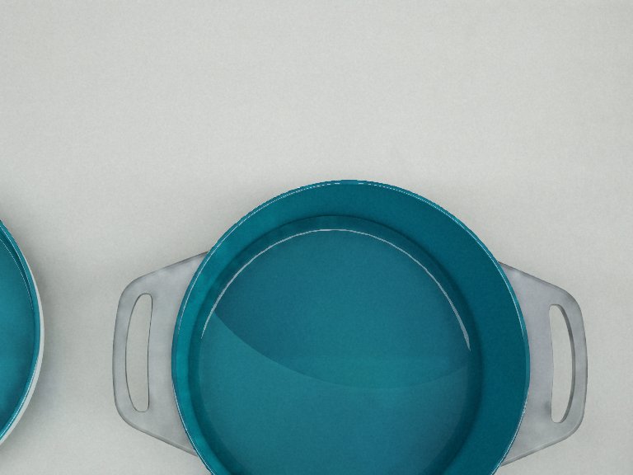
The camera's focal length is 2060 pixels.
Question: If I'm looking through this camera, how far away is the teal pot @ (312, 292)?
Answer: 0.725 m

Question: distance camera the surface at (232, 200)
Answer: 0.726 m

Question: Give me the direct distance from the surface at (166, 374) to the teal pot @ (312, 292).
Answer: 0.099 m

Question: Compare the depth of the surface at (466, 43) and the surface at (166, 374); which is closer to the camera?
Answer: The surface at (166, 374)

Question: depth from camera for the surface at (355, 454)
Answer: 0.719 m

